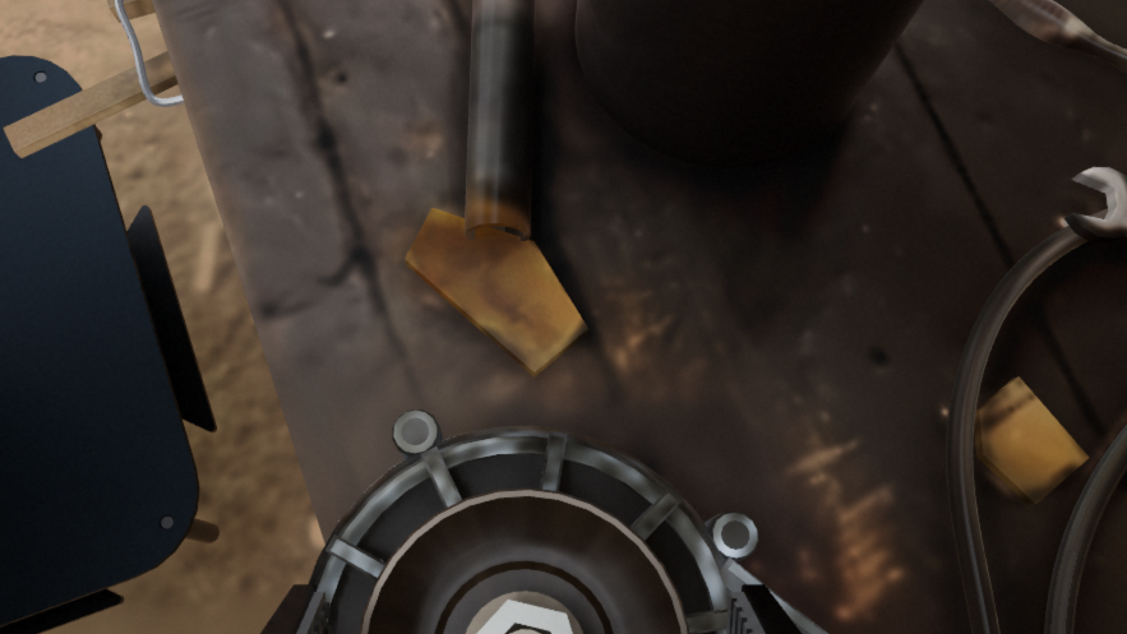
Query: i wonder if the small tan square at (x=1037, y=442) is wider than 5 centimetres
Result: no
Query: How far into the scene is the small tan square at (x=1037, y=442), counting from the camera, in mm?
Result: 318 millimetres
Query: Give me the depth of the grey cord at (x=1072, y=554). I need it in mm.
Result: 307 millimetres
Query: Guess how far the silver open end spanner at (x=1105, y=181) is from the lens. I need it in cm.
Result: 33.3 centimetres
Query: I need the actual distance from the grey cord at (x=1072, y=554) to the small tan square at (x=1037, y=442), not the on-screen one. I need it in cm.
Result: 3.8 centimetres
